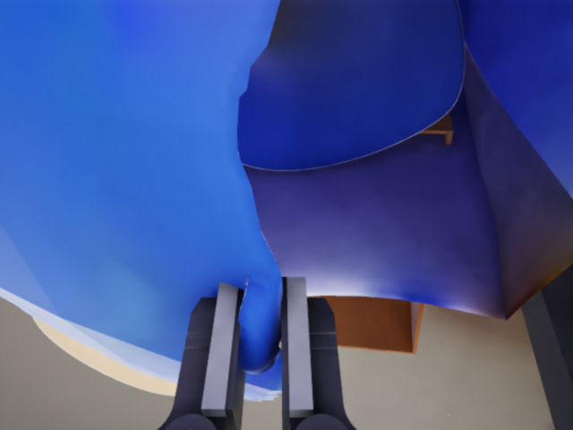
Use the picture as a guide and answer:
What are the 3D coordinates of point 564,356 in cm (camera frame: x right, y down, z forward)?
(63.5, 32.4, 105.5)

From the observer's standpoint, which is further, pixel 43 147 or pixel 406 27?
pixel 406 27

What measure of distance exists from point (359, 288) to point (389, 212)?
0.123m

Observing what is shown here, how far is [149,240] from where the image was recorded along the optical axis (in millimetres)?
120

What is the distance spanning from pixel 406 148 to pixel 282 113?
0.183 m

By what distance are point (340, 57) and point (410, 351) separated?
64.0cm

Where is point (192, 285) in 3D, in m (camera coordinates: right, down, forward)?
(-0.026, 0.019, 0.128)

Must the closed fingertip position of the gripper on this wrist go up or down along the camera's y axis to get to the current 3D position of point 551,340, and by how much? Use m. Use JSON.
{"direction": "down", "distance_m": 0.277}

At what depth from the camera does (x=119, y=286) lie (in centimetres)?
14.5

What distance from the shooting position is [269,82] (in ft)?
1.731

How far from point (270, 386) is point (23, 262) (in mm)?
96

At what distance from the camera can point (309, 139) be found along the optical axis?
594 millimetres

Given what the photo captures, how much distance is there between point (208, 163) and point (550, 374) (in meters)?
1.275

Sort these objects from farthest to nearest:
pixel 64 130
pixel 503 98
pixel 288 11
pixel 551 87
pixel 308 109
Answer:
pixel 308 109
pixel 288 11
pixel 503 98
pixel 551 87
pixel 64 130

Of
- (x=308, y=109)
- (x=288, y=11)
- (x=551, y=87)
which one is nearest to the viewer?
(x=551, y=87)

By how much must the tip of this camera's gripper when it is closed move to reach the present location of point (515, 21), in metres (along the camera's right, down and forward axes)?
(0.194, -0.186, 0.252)

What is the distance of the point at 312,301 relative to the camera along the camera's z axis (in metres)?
0.121

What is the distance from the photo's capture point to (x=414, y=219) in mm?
503

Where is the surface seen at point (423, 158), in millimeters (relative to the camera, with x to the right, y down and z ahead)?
(179, -74, 604)

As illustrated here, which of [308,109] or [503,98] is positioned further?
[308,109]

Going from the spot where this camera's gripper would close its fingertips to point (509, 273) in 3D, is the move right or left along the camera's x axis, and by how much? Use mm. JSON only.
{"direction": "right", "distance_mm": 198}

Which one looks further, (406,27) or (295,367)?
(406,27)

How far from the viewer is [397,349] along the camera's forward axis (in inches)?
36.53

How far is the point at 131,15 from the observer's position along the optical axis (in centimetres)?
8.1

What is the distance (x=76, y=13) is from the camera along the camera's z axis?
84mm

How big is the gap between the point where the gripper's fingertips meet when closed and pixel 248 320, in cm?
1.6

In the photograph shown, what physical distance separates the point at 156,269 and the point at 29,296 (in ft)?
0.292
